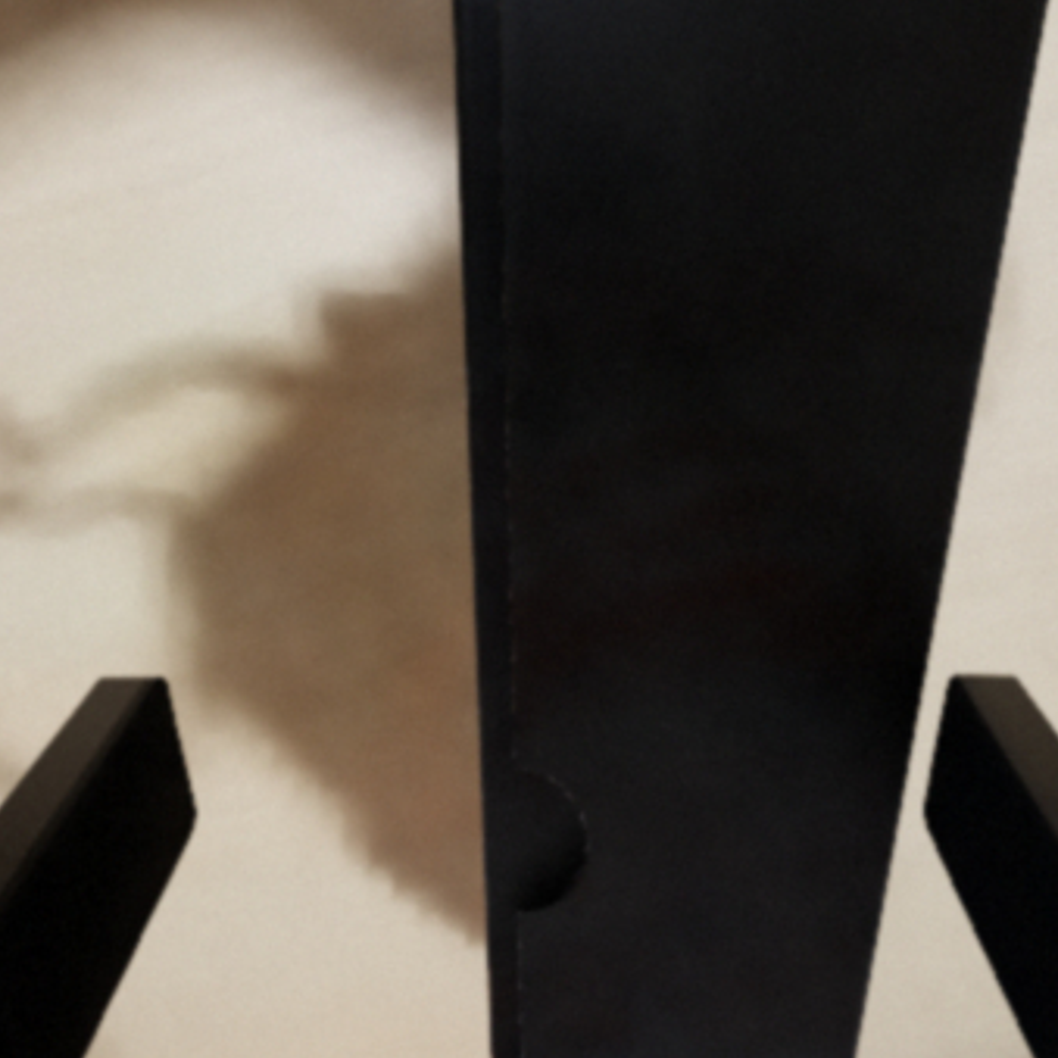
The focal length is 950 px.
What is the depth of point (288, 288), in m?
0.236
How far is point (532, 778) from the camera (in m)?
0.116
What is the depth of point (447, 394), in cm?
24.6
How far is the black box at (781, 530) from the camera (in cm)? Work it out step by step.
Physical span ~ 5.1 cm
Endpoints: (471, 530), (951, 530)
Span in the image = 951 - 471 = 480 px
Distance from the camera = focal length * physical span / span in the image = 950 * 5.1 / 480 = 10.1 cm
